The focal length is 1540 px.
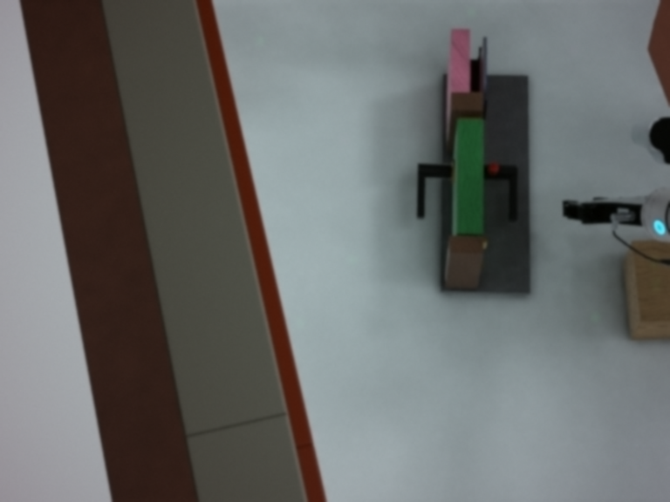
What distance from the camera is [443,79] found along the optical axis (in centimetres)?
194.3

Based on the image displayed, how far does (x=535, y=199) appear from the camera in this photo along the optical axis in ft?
6.210

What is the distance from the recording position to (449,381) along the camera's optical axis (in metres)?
1.814

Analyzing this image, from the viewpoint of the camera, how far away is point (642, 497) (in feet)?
5.770

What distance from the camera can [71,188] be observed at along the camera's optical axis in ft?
8.972

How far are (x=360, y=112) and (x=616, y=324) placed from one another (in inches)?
16.36

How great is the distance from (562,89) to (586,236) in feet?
0.661

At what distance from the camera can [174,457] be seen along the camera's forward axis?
255.6 cm

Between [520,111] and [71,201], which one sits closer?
[520,111]

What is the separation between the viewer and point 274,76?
196.3 centimetres

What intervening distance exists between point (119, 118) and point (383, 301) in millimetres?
1076

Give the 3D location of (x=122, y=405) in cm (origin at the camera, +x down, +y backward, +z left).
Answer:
(26.1, -259.1, 35.8)

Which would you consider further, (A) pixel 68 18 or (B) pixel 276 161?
(A) pixel 68 18

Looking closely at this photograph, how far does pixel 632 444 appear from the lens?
1780 mm

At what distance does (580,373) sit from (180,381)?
3.920 ft

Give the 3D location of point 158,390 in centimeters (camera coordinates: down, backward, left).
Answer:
(23.5, -259.9, 29.9)

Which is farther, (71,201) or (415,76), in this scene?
(71,201)
